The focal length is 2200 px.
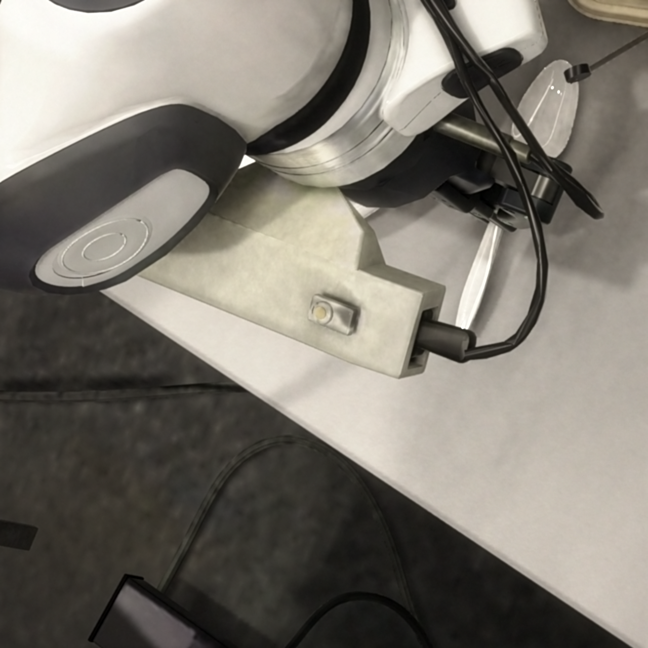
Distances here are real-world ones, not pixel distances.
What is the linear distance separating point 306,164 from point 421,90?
0.173 feet

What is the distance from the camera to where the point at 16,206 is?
76.2cm

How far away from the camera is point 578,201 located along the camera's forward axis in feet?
2.653

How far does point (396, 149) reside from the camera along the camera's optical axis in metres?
0.850

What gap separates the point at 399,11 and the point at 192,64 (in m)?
0.115

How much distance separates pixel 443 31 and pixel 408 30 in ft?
0.053

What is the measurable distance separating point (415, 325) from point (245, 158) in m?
0.312

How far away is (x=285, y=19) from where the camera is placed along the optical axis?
2.466 ft

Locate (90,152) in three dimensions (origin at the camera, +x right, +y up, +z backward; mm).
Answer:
(-80, 59, -756)

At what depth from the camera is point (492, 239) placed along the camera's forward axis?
1031mm

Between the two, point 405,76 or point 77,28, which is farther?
point 405,76

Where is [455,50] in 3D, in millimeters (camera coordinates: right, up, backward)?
(49, 101, -815)

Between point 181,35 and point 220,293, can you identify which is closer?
point 181,35

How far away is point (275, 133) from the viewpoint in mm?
806

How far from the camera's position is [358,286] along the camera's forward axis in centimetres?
84.8

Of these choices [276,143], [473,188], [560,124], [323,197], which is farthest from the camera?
[560,124]

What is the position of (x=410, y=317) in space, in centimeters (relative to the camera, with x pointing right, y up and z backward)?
(3.3, 0.3, -83.6)

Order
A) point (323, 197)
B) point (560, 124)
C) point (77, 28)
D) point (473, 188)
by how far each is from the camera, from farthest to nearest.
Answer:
1. point (560, 124)
2. point (473, 188)
3. point (323, 197)
4. point (77, 28)

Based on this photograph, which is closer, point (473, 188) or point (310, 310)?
point (310, 310)

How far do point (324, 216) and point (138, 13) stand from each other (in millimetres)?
170

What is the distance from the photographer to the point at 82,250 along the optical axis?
0.784 meters

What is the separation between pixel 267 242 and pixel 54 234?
127 mm

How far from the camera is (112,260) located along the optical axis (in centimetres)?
79.9
